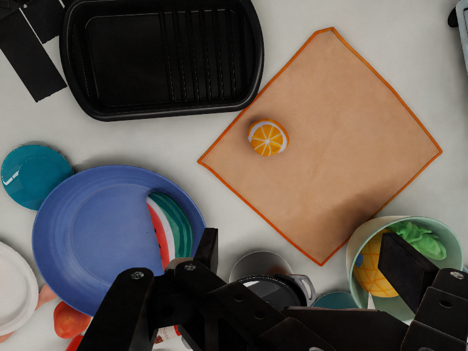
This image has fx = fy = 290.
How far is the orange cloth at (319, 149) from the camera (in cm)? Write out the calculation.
True size ≈ 27.8 cm
Endpoints: (255, 212), (388, 83)
Size in pixels = √((388 - 255)² + (212 - 83)²) = 185 px
Depth = focal length · true size / size in pixels = 290 · 27.8 / 185 = 43.6 cm
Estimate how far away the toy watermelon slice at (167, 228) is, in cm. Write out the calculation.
True size ≈ 5.3 cm
Endpoints: (154, 232), (191, 223)
Size in pixels = √((191 - 154)² + (232 - 223)²) = 38 px
Depth = focal length · true size / size in pixels = 290 · 5.3 / 38 = 40.4 cm
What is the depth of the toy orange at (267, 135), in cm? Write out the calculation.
True size ≈ 5.4 cm
Endpoints: (259, 119), (276, 154)
Size in pixels = √((276 - 259)² + (154 - 119)²) = 39 px
Depth = focal length · true size / size in pixels = 290 · 5.4 / 39 = 40.2 cm
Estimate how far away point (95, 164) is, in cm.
42.5
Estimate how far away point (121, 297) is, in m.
0.094
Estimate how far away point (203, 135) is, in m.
0.427
